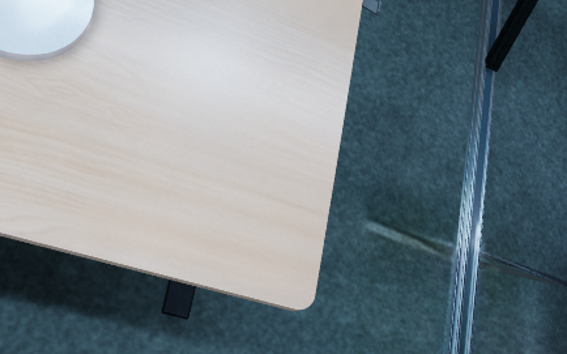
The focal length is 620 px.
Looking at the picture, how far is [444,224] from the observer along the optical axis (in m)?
1.688

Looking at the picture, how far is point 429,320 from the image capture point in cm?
156.6

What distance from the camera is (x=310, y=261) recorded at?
82.6cm

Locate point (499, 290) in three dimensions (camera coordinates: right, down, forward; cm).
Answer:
(59.6, 31.7, 168.5)

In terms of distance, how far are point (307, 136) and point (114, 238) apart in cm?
30.7

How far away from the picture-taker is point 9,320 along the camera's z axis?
1198 millimetres

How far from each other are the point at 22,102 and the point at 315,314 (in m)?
0.896

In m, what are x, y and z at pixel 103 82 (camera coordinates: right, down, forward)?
(-0.225, -0.114, 0.801)

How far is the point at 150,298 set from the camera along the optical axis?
4.320 ft

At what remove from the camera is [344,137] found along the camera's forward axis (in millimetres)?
1653

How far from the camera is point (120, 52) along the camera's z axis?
2.703ft

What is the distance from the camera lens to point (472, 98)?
1874mm

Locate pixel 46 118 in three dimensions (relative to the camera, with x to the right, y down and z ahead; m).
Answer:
(-0.283, -0.066, 0.759)

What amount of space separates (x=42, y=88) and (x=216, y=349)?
0.755 metres

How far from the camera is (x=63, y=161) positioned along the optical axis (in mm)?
749
